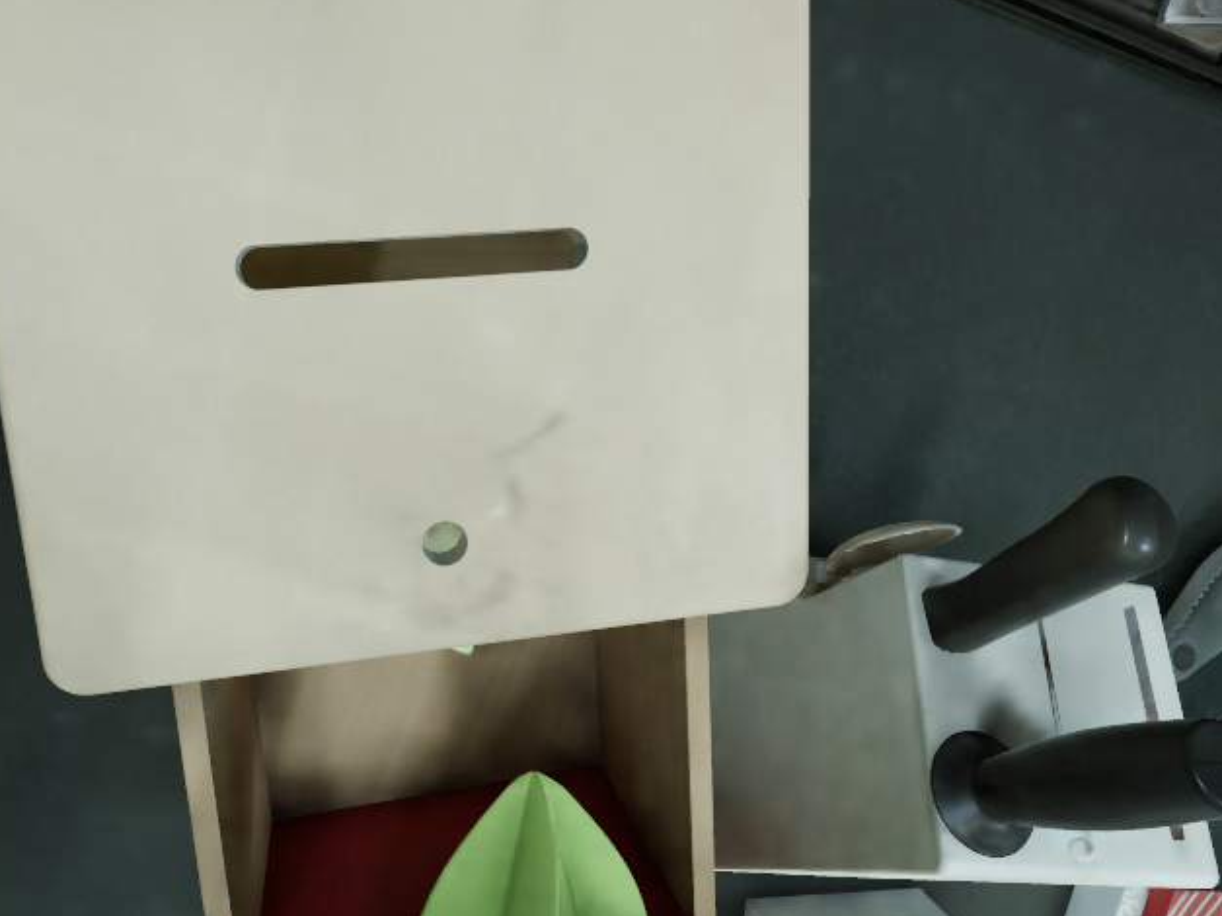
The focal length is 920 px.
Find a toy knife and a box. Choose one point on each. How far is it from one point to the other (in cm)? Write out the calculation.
Toy knife: at (1098, 552), depth ≈ 15.8 cm
Box: at (232, 256), depth ≈ 15.9 cm
Difference across the image ≈ 15.8 cm
Depth difference = 15.9 − 15.8 = 0.1 cm
Distance = √(difference across the image² + depth difference²) = √(15.8² + 0.1²) = 15.8 cm
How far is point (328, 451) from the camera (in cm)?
16.8
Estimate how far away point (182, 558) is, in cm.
16.7
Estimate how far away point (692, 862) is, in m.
0.214
